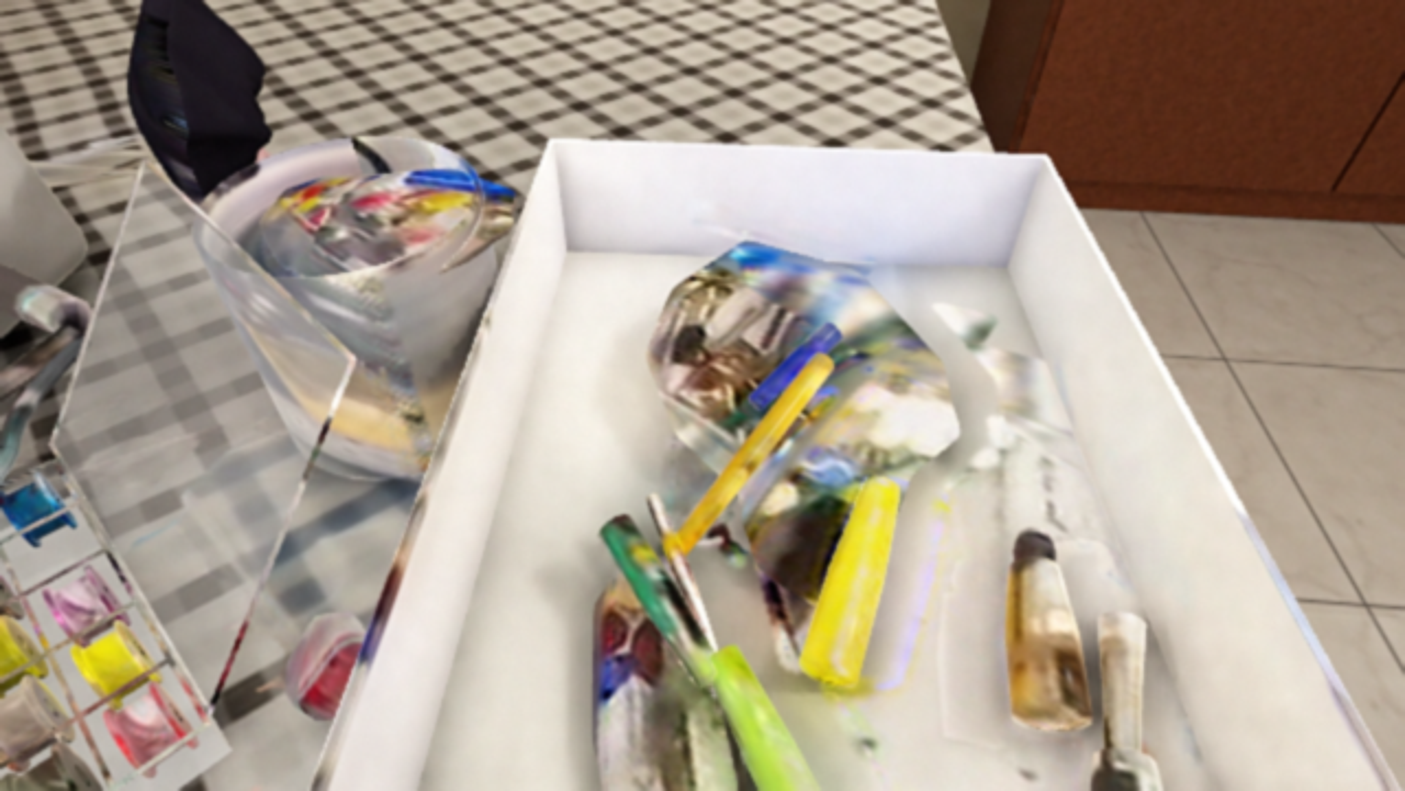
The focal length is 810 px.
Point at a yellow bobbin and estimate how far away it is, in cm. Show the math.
Pixel: (115, 664)
Opposite edges: (83, 675), (139, 639)
Span in the image = √((139 - 83)² + (675 - 639)²) = 67 px
Physical span ≈ 1.6 cm
Depth = focal length × physical span / span in the image = 810 × 1.6 / 67 = 19.3 cm
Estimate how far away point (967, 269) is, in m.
0.356
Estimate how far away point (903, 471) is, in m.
0.254
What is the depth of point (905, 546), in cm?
25.0
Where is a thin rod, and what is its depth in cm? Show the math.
Pixel: (668, 546)
Opposite edges: (651, 494), (714, 652)
Span in the image = √((714 - 651)² + (652 - 494)²) = 170 px
Physical span ≈ 4.9 cm
Depth = focal length × physical span / span in the image = 810 × 4.9 / 170 = 23.3 cm
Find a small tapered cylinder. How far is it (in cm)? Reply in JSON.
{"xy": [1059, 697], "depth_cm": 19.3}
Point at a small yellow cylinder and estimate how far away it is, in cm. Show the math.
Pixel: (850, 622)
Opposite edges: (827, 573), (882, 588)
Span in the image = √((882 - 827)² + (588 - 573)²) = 57 px
Physical span ≈ 1.5 cm
Depth = focal length × physical span / span in the image = 810 × 1.5 / 57 = 21.3 cm
